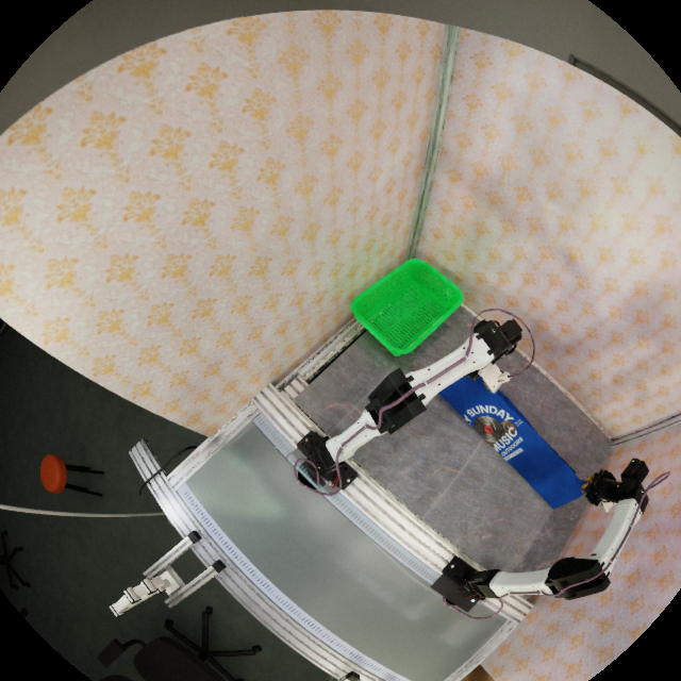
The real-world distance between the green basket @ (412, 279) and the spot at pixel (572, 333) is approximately 0.65 meters.
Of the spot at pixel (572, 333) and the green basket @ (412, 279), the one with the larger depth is the green basket @ (412, 279).
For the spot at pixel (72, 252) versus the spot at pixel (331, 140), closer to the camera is the spot at pixel (72, 252).
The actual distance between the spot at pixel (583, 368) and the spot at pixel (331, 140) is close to 1.06 meters.
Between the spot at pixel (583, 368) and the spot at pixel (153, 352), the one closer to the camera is the spot at pixel (153, 352).
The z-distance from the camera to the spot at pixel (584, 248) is 0.56 meters.
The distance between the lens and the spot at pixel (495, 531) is 0.68 meters.
